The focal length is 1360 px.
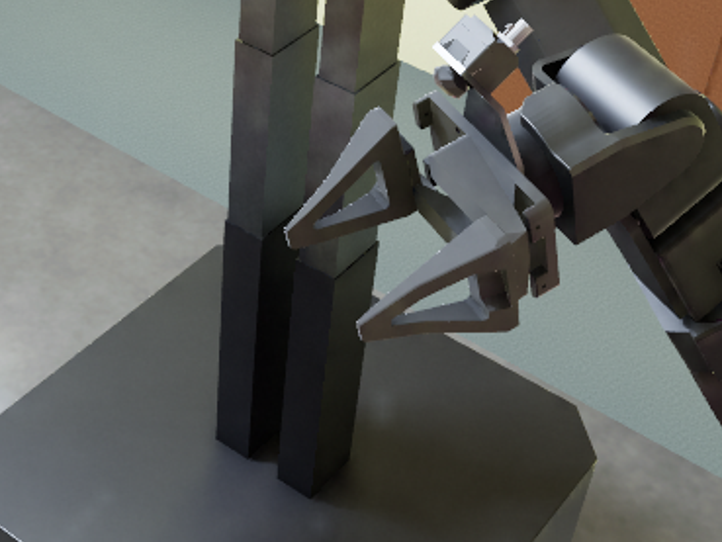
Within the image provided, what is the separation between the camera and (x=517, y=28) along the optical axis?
2.025ft

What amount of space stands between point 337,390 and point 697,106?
885 millimetres

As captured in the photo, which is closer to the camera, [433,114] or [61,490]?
[433,114]

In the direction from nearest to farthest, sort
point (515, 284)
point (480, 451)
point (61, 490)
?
point (515, 284)
point (61, 490)
point (480, 451)

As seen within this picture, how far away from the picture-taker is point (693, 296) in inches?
32.18

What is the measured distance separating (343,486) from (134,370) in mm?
316

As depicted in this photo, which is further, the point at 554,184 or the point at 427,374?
the point at 427,374

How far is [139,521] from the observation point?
155.9 centimetres

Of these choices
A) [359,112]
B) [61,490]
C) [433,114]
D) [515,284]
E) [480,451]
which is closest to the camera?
[515,284]

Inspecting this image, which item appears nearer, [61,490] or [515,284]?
[515,284]

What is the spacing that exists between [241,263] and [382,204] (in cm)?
74.6

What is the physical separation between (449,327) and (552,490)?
104.2 cm

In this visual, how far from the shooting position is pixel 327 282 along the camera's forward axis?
1.385 metres

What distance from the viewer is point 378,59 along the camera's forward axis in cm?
124.4

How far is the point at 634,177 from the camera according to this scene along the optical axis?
26.73 inches

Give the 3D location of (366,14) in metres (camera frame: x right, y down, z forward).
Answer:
(0.005, -0.223, 1.184)

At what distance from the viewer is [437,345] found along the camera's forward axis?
5.983 feet

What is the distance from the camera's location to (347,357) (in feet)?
4.925

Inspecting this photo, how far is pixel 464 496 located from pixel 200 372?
0.370 metres

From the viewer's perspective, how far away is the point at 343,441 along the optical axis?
63.52 inches

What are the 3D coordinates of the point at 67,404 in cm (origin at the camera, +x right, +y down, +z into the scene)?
(-36.6, 16.7, 168.0)

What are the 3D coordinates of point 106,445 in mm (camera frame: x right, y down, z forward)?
(-309, 212, 1638)

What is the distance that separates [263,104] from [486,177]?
68.1 cm
